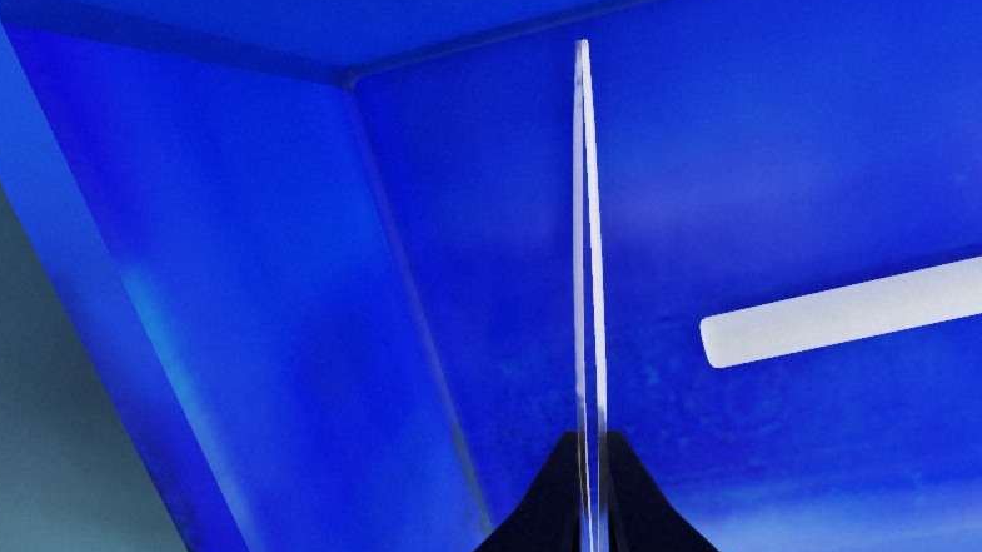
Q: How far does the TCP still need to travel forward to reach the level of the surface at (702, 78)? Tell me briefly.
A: 2.3 cm from the fingertips.
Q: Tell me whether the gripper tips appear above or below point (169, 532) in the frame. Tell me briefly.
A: The gripper tips appear above point (169, 532) in the frame.
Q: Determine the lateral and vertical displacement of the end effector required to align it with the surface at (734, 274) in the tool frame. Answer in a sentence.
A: The sideways and vertical offset from the gripper's axis to the surface at (734, 274) is 2.9 cm to the right and 3.3 cm up.
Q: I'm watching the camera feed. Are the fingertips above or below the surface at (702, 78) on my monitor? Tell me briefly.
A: The fingertips appear below the surface at (702, 78) in the photo.
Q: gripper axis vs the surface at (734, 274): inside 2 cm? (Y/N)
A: N
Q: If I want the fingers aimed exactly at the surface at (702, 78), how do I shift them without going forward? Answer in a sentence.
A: The move is 1.9 cm to the right and 7.1 cm up.
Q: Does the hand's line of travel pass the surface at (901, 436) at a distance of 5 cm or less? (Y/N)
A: N
